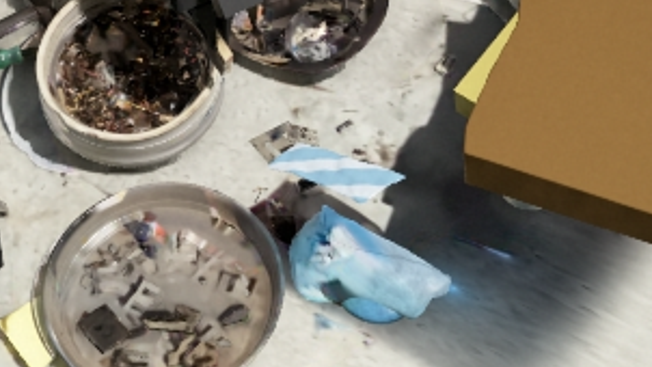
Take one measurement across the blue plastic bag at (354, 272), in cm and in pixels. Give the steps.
Physical size ≈ 15.5 cm
Edge pixels: (293, 239), (422, 310)
Size in the image = √((422 - 293)² + (310 - 239)²) = 147 px
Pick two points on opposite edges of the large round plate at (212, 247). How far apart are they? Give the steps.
Physical size ≈ 24.4 cm
Edge pixels: (41, 290), (284, 290)
Size in the image = 284 - 41 = 243 px
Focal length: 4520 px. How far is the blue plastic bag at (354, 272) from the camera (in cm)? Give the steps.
Distance from the camera = focal length · physical size / size in the image = 4520 · 15.5 / 147 = 476.6 cm
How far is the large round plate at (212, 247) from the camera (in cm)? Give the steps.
Distance from the camera = focal length · physical size / size in the image = 4520 · 24.4 / 243 = 453.9 cm
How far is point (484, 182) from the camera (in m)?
4.38
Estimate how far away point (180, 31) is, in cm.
462.8
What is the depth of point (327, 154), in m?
4.49
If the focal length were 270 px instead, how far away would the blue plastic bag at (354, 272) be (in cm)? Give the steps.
Distance from the camera = focal length · physical size / size in the image = 270 · 15.5 / 147 = 28.5 cm
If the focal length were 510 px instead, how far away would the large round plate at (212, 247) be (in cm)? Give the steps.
Distance from the camera = focal length · physical size / size in the image = 510 · 24.4 / 243 = 51.2 cm
